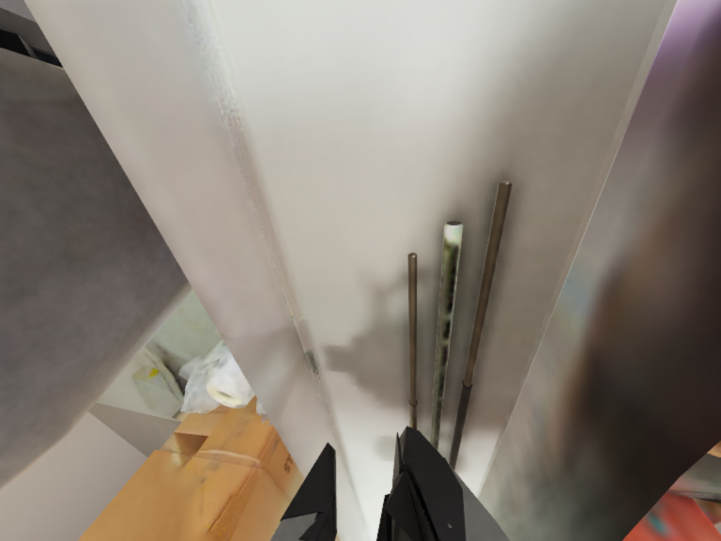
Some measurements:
I want to know how far the spot at pixel column 525, row 370 is from the camera. Answer in a sentence.
=> The camera's distance to the spot at pixel column 525, row 370 comes out to 114 mm.
I want to know how far the thin rod located at column 412, row 352 is from the camera. Answer in a sentence.
=> The camera's distance to the thin rod located at column 412, row 352 comes out to 119 mm.
I want to know how far the spot at pixel column 232, row 317 is from the camera. Answer in a sentence.
=> The camera's distance to the spot at pixel column 232, row 317 comes out to 91 mm.
